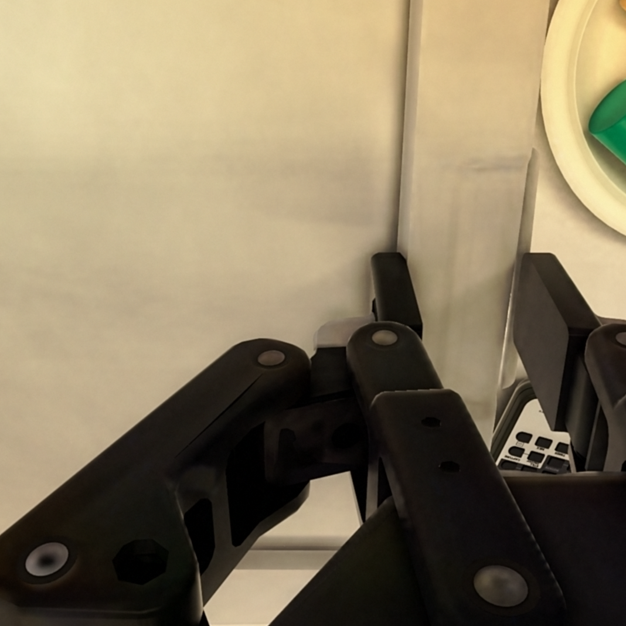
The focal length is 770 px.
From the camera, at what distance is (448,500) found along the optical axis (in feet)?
0.273

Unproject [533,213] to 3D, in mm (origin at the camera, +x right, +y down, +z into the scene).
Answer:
(47, -21, 165)

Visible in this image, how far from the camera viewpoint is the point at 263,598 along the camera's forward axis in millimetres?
206

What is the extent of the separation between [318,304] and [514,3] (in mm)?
73

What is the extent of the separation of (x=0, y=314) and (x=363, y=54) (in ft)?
0.320

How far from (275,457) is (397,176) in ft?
0.218

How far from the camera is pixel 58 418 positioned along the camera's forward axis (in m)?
0.187

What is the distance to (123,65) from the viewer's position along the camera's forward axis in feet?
0.485

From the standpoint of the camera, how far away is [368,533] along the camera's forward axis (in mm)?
90

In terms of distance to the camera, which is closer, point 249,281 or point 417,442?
point 417,442

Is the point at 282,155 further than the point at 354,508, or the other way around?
the point at 354,508

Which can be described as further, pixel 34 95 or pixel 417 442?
pixel 34 95

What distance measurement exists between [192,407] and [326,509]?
0.333ft

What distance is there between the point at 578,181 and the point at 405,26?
196mm

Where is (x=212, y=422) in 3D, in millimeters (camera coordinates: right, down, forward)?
(-14, 15, 104)

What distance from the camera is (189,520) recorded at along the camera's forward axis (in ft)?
0.354

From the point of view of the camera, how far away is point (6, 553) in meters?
0.083

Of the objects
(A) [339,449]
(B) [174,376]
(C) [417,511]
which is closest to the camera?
(C) [417,511]

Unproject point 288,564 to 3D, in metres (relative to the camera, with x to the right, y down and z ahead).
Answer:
(-0.006, 0.065, 0.202)

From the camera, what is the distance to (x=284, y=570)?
0.201 metres

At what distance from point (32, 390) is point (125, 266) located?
4.1 cm

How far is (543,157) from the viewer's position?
330 millimetres

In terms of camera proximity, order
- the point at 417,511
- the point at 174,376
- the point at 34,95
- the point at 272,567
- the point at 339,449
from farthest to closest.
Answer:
the point at 272,567 → the point at 174,376 → the point at 34,95 → the point at 339,449 → the point at 417,511
